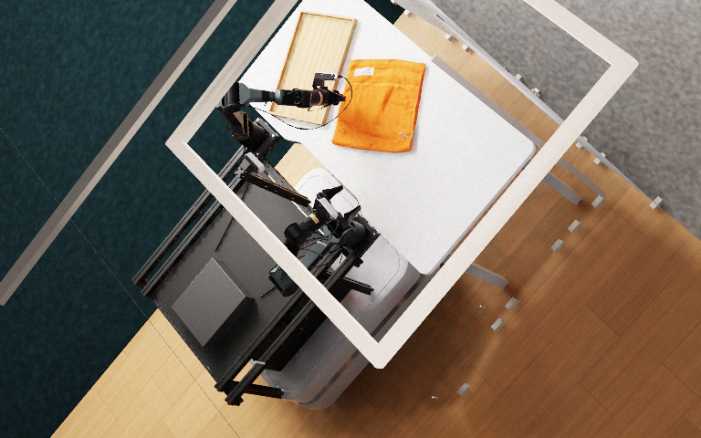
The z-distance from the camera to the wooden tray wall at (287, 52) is 4.53m.
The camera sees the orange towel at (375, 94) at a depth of 4.31m.
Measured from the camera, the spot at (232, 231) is 4.48m away.
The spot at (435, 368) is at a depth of 4.78m.
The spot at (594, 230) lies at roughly 4.58m from the camera.
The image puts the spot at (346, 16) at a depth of 4.43m.
